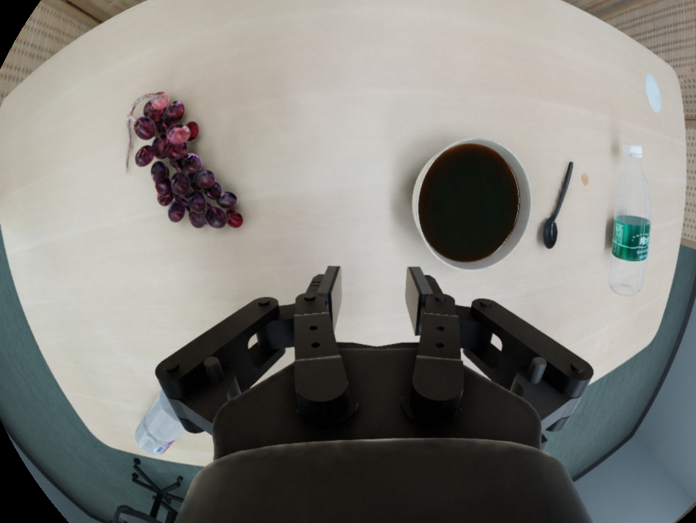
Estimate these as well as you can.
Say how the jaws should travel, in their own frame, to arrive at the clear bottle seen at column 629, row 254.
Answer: right 372 mm, down 33 mm, forward 134 mm
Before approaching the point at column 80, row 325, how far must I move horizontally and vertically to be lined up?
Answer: left 426 mm, down 115 mm
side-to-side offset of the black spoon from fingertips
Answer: right 221 mm
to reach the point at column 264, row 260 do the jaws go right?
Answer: no
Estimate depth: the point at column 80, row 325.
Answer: about 241 mm
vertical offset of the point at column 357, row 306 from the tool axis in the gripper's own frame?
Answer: down 82 mm
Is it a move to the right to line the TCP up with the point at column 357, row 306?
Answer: no
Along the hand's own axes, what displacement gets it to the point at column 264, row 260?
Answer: left 107 mm, down 26 mm, forward 114 mm
